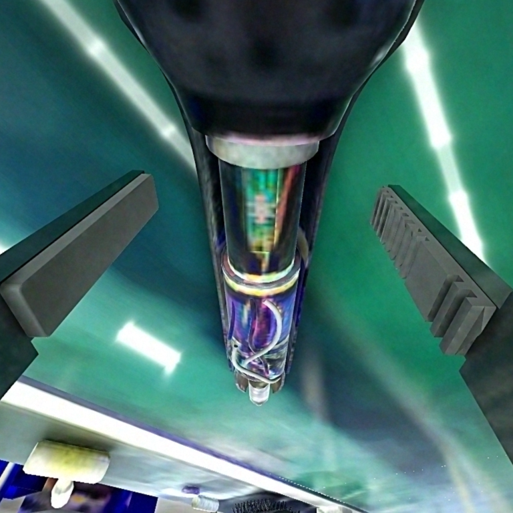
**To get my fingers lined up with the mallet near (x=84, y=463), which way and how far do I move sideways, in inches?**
About 8.7 inches to the left.

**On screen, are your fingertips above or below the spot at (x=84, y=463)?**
In the picture, the fingertips are above the spot at (x=84, y=463).

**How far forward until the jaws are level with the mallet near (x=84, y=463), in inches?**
That'd be 2.1 inches.

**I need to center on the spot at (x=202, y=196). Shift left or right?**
Left, as far as I can tell.

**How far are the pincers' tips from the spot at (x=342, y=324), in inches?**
I estimate 5.4 inches.

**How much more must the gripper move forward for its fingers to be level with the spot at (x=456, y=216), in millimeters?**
The spot at (x=456, y=216) is 46 millimeters ahead.

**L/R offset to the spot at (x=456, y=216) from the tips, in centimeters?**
Close to 9.4 centimeters to the right.

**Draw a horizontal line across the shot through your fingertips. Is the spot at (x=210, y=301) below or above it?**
In the shot, the spot at (x=210, y=301) is below the fingertips.

